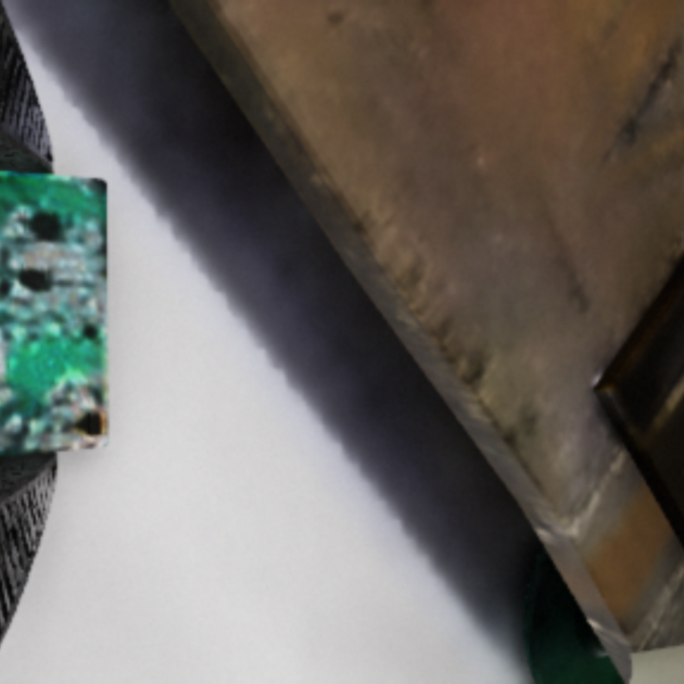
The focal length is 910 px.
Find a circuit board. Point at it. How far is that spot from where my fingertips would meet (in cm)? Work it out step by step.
Where the fingertips would meet: pixel (45, 314), depth ≈ 20.1 cm
Circuit board: pixel (17, 286), depth ≈ 18.6 cm
Ahead = object depth − fingertip depth = 18.6 − 20.1 = -1.5 cm
Right of the fingertips ≈ 0.0 cm
Down from the fingertips ≈ -0.5 cm
Total distance = √(ahead² + right² + down²) = √((-1.5)² + 0.0² + (-0.5)²) = 1.6 cm
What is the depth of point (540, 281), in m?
0.182
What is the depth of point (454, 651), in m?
0.288
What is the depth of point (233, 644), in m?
0.239
